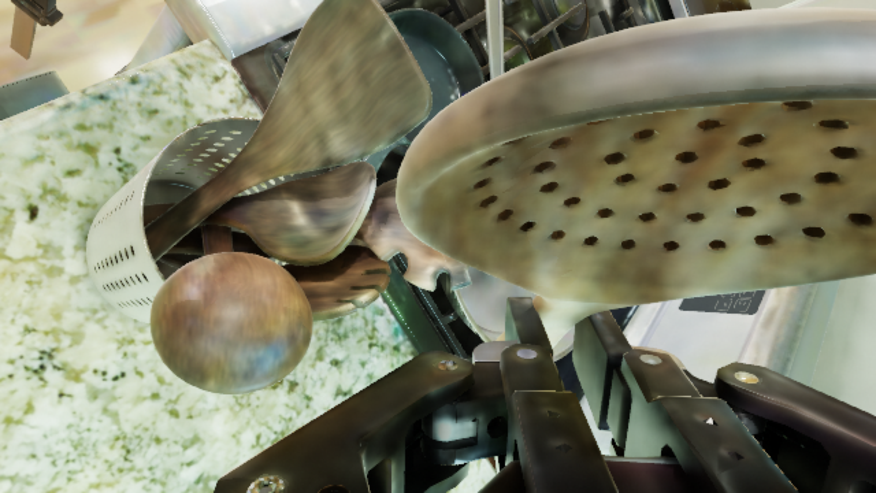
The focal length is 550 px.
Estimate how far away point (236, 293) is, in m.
0.250
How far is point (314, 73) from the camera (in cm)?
27.7
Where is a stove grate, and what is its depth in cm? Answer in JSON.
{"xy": [542, 15], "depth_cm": 79.3}
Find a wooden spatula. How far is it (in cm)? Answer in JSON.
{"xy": [312, 125], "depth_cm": 29.6}
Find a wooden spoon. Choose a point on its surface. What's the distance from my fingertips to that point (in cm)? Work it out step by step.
Where the fingertips would meet: pixel (551, 328), depth ≈ 16.9 cm
Wooden spoon: pixel (252, 297), depth ≈ 25.1 cm
Ahead = object depth - fingertip depth = 25.1 - 16.9 = 8.2 cm
Right of the fingertips ≈ -12.0 cm
Down from the fingertips ≈ -0.2 cm
Straight-line distance = sqrt(ahead^2 + right^2 + down^2) = sqrt(8.2^2 + (-12.0)^2 + (-0.2)^2) = 14.5 cm
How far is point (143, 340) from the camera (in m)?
0.429
